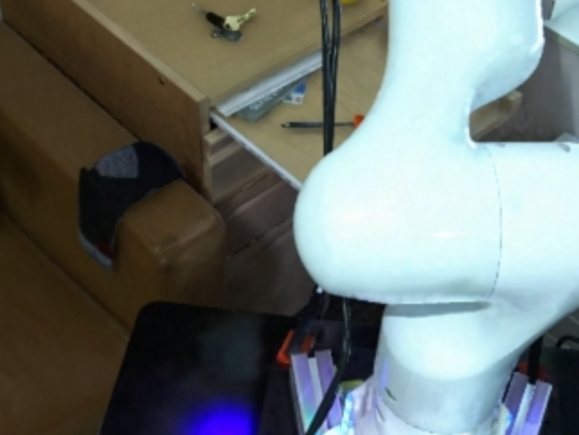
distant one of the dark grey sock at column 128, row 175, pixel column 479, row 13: The dark grey sock at column 128, row 175
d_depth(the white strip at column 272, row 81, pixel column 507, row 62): 0.76m
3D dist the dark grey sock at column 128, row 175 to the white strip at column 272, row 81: 0.28m
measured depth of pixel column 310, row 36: 1.43m
